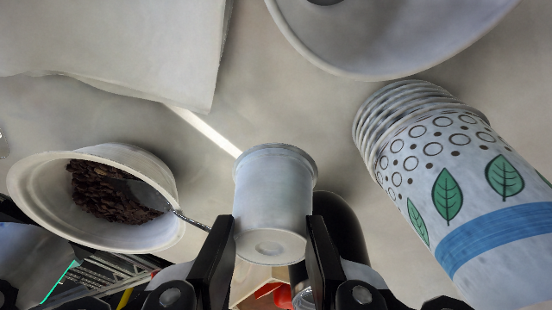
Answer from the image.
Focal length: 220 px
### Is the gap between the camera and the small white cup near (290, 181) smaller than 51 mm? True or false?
False.

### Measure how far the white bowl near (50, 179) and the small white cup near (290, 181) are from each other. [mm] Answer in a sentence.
The direct distance between the white bowl near (50, 179) and the small white cup near (290, 181) works out to 261 mm.

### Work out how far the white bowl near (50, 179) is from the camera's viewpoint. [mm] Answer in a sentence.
The distance from the camera to the white bowl near (50, 179) is 224 mm.

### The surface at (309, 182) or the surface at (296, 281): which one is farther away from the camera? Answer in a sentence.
From the camera's viewpoint, the farther of the surface at (309, 182) and the surface at (296, 281) is the surface at (296, 281).

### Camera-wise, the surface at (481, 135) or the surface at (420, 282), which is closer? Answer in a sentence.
The nearer to the camera, of the surface at (481, 135) and the surface at (420, 282), is the surface at (481, 135).

